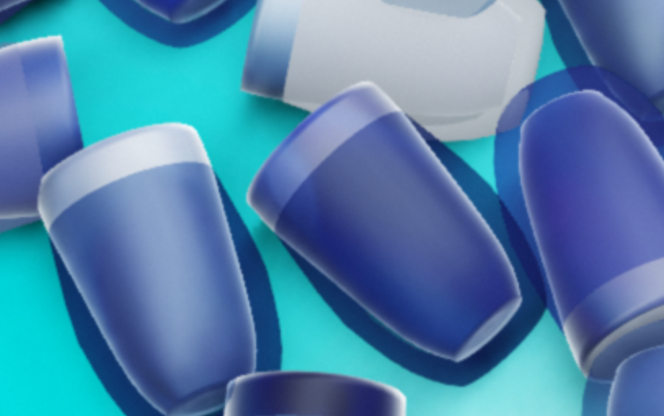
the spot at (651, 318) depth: 40 in
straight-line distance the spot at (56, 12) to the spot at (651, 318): 6 in
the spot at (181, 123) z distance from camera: 42 in
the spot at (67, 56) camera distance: 42 in
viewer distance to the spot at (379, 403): 40 in
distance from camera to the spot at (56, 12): 43 in
